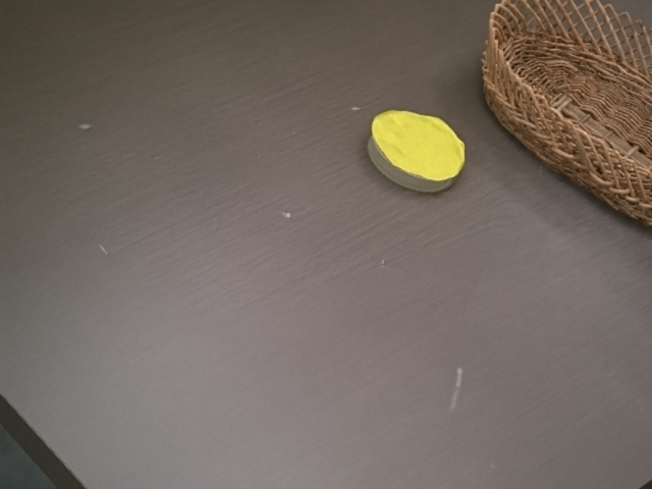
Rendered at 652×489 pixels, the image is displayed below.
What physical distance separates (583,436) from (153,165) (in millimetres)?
422

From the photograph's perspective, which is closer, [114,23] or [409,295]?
[409,295]

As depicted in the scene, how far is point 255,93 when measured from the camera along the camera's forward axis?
1754mm

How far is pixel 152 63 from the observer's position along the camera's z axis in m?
1.731

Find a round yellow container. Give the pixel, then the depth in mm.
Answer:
[428,142], 1762 mm

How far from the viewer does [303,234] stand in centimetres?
163.7

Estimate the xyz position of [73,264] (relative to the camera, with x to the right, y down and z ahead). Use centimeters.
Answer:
(-19.6, 1.5, 151.3)

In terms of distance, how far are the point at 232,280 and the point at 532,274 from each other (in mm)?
294

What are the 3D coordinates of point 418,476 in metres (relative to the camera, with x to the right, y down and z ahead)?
(0.070, 0.177, 1.482)

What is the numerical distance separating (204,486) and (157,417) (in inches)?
2.66

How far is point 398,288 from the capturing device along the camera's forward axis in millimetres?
1631

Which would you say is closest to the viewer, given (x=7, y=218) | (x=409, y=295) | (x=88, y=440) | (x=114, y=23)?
(x=88, y=440)

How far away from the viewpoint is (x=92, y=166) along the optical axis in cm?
160.3

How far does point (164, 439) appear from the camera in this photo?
4.649 ft

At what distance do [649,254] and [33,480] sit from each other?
87.3cm

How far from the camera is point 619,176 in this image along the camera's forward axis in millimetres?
1840

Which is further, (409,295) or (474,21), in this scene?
(474,21)

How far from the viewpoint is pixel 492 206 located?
175.9 cm

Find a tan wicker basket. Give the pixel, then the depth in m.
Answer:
(567, 143), 1.792 m
